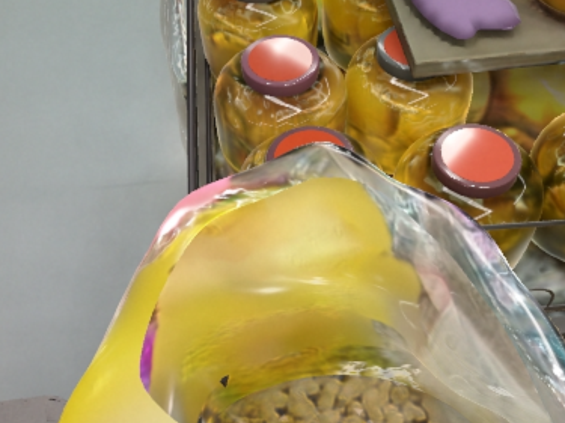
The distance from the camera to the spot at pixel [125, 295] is twelve inches.
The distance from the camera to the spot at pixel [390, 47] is twenty-six inches.
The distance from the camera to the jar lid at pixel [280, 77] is twenty-five inches.
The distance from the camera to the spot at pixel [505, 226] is nineteen inches.
